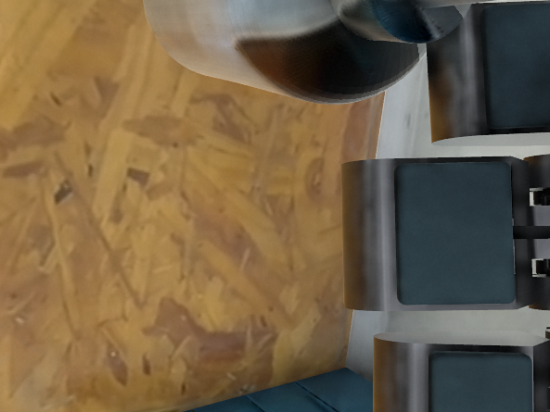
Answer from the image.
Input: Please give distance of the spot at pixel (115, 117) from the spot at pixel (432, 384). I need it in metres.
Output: 0.225
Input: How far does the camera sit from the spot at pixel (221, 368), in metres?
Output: 0.352
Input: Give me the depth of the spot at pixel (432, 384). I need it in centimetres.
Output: 9.9
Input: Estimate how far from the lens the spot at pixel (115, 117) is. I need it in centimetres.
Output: 29.1
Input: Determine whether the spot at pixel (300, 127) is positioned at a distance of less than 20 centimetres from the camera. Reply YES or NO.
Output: NO
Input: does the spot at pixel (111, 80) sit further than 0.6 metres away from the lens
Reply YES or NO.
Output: NO
